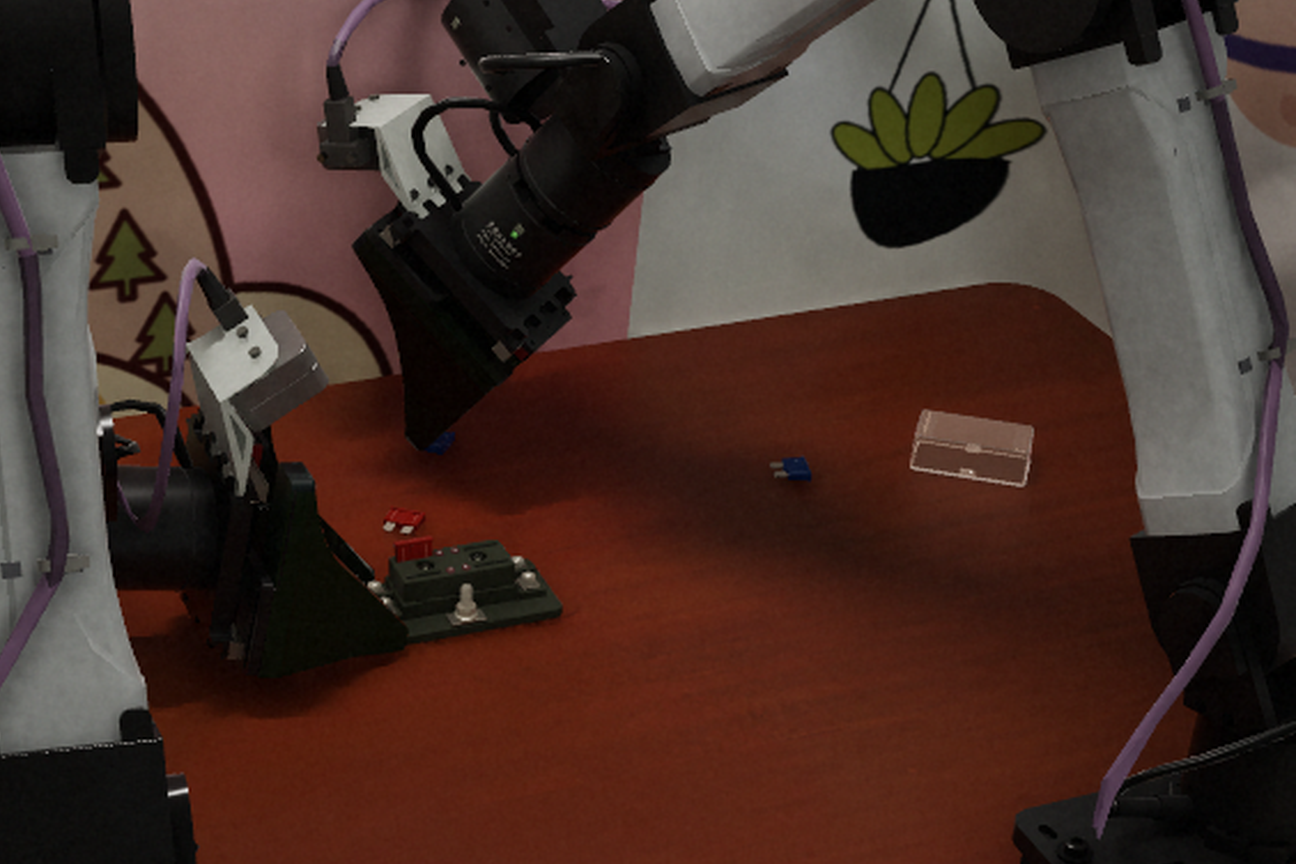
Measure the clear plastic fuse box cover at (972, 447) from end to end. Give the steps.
Actual size ≈ 6.1 cm
Edge pixels: (914, 438), (1028, 456)
Size in pixels = √((1028 − 914)² + (456 − 438)²) = 115 px
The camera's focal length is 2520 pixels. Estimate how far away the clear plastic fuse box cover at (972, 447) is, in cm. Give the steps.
Depth = focal length × actual size ÷ size in pixels = 2520 × 6.1 ÷ 115 = 133.7 cm
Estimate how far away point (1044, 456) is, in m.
1.38
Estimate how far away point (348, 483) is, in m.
1.33
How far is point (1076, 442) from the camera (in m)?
1.40
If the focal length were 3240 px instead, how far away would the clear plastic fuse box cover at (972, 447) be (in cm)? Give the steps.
Depth = focal length × actual size ÷ size in pixels = 3240 × 6.1 ÷ 115 = 171.9 cm
